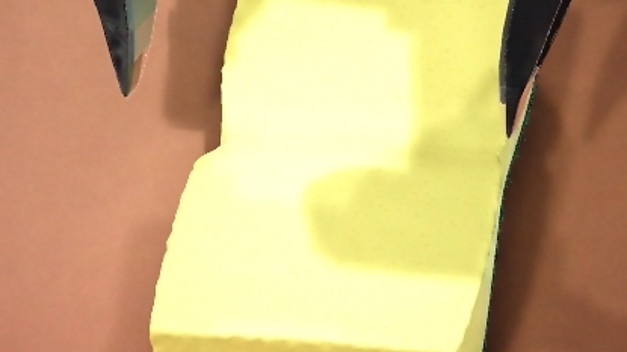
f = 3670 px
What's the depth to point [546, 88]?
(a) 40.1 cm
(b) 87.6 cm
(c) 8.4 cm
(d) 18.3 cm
(b) 87.6 cm
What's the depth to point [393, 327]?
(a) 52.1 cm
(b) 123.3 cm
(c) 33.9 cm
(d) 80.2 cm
(d) 80.2 cm
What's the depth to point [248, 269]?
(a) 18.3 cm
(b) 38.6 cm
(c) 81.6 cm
(c) 81.6 cm
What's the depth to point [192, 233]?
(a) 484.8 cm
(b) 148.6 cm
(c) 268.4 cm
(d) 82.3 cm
(d) 82.3 cm
